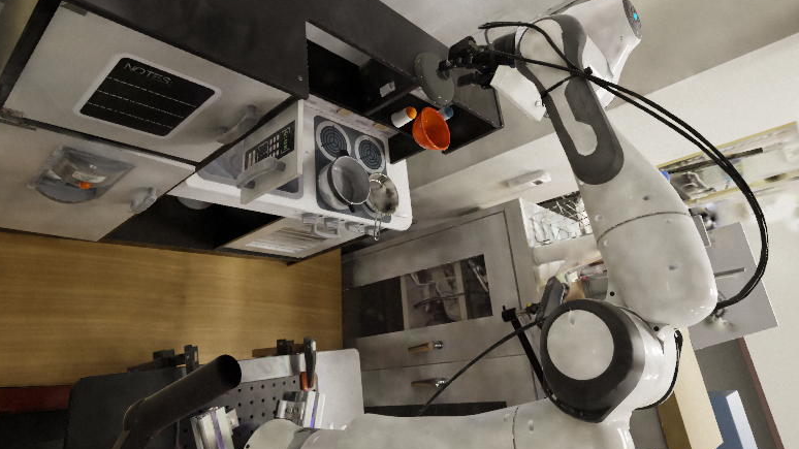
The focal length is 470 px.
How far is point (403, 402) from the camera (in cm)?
157.2
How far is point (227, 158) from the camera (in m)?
1.05
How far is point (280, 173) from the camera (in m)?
0.66
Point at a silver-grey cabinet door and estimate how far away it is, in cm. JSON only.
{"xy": [39, 171], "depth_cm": 78.7}
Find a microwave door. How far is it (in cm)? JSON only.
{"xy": [284, 133], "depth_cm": 67.7}
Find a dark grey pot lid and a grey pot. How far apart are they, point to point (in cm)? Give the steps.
Dark grey pot lid: pixel (442, 96), depth ≈ 93.6 cm
Grey pot: pixel (354, 185), depth ≈ 121.2 cm
Offset across the image ≈ 27.4 cm
Depth offset = 121.2 - 93.6 = 27.6 cm
Straight-line distance = √(offset across the image² + depth offset²) = √(27.4² + 27.6²) = 38.9 cm
